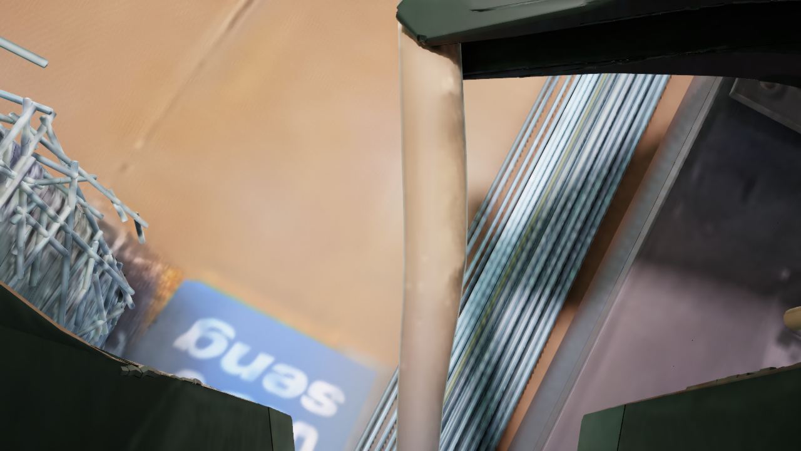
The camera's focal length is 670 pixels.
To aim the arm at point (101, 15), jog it 14.1 cm left and 3.3 cm up.
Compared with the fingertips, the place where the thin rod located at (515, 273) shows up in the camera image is higher.
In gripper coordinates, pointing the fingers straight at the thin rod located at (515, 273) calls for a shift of 4.1 cm right and 5.9 cm down.
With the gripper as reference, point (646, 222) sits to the right.
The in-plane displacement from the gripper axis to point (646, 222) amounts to 8.1 cm right and 2.7 cm down.
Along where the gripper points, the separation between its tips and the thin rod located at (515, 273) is 16.1 cm.
